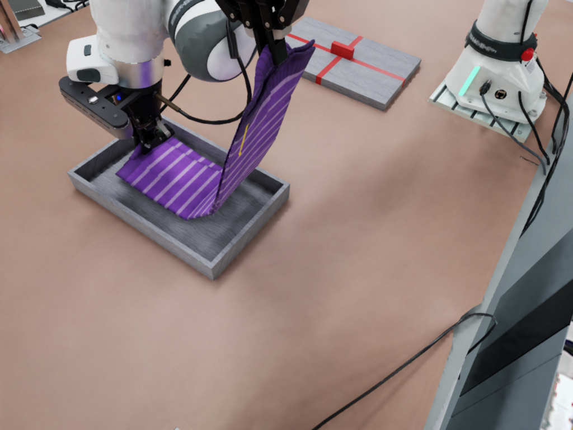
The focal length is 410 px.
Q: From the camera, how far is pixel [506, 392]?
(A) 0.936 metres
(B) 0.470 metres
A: A
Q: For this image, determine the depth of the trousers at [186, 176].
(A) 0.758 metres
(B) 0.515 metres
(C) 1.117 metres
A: A
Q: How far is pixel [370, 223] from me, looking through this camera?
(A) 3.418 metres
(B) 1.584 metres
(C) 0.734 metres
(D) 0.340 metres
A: C
